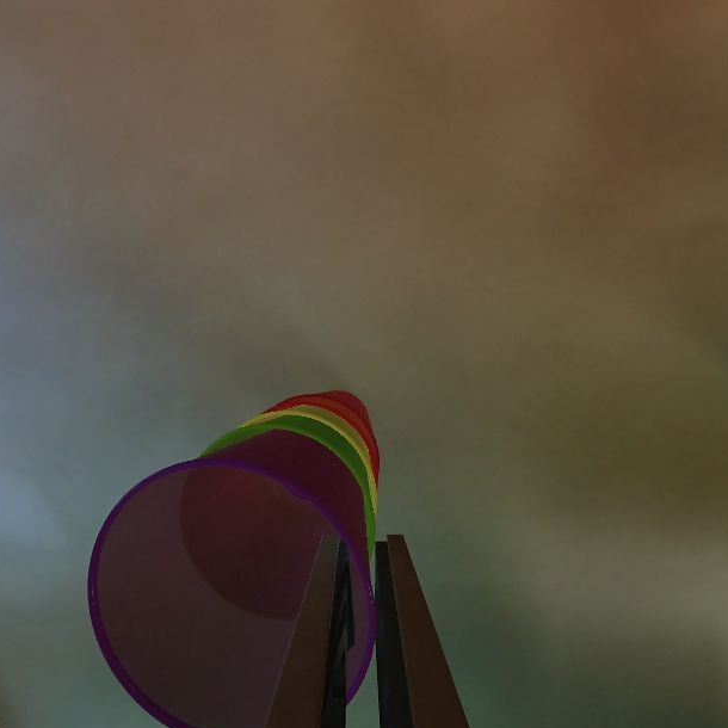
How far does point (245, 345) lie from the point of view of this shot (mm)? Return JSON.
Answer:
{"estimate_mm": 234}
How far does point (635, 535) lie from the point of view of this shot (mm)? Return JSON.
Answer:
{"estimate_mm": 219}
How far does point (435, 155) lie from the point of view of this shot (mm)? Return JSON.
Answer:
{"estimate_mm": 211}
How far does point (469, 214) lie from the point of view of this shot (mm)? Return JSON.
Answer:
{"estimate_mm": 212}
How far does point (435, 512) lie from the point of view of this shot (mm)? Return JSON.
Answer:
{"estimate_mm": 230}
